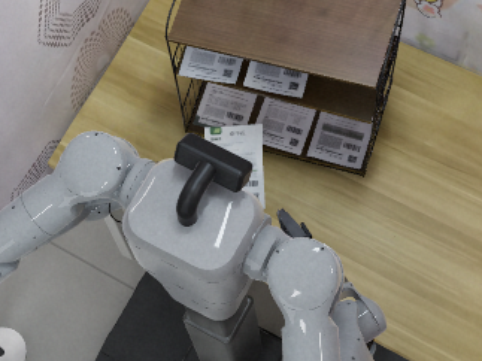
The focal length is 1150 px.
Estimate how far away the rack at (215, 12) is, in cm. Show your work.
Real span ≈ 42.8 cm
Edge pixels: (165, 26), (392, 81)
Span in pixels = √((392 - 165)² + (81 - 26)²) = 234 px
Distance from the camera = focal length × real span / span in pixels = 1150 × 42.8 / 234 = 210.3 cm
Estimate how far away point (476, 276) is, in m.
2.28
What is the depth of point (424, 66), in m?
2.46
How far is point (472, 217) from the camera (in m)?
2.33
